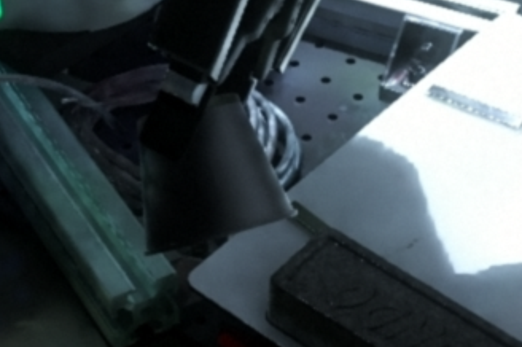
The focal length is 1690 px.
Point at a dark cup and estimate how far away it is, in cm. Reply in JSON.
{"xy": [233, 155], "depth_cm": 74.3}
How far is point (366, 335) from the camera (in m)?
0.792
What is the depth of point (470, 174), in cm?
92.0
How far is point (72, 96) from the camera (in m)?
0.993
